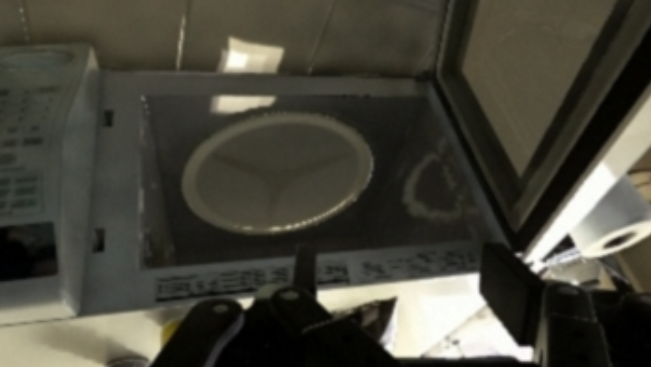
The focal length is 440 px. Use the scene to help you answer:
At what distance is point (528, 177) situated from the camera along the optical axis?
0.41 m

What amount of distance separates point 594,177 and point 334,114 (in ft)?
1.08

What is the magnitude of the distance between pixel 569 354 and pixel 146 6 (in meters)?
0.50

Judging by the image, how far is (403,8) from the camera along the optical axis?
535 mm

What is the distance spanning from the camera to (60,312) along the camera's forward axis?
313 millimetres

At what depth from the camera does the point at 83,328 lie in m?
0.34

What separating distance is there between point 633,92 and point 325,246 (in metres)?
0.60

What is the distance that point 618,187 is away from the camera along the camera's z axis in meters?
0.47

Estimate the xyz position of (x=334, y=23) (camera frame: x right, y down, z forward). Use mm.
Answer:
(9, -183, 531)

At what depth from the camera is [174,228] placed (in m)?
0.70

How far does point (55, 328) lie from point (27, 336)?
0.02m

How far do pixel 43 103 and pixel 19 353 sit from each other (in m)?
0.22

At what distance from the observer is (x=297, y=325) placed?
10.3 centimetres

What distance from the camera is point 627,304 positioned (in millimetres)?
114

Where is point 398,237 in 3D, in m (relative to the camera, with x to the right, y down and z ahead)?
(0.113, 0.091, 0.687)

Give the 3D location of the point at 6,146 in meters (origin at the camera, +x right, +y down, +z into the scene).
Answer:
(-0.275, -0.029, 0.373)

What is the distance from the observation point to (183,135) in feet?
1.79

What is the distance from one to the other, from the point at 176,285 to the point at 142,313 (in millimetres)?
34
